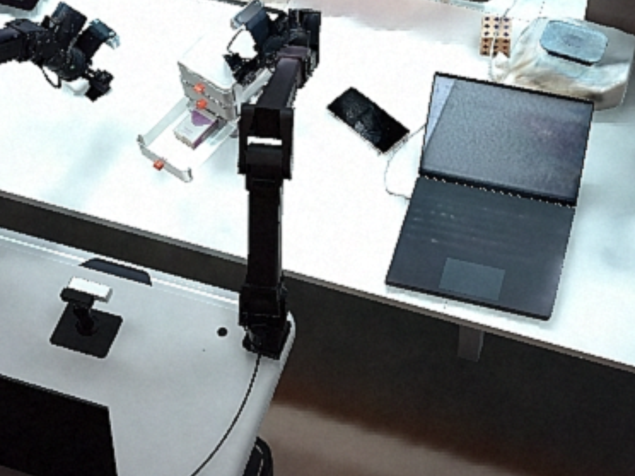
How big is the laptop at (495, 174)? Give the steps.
True size ≈ 41.2 cm
Edge pixels: (467, 303), (515, 87)
Size in the image = sqrt((515 - 467)^2 + (303 - 87)^2) = 221 px
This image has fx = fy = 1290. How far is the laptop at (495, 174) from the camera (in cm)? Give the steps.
Distance = focal length * true size / size in the image = 1290 * 41.2 / 221 = 240.5 cm
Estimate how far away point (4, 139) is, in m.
2.551
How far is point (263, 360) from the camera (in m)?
2.254
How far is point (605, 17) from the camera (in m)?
2.576
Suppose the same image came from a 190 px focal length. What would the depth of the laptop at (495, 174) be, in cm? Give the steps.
Distance = focal length * true size / size in the image = 190 * 41.2 / 221 = 35.4 cm
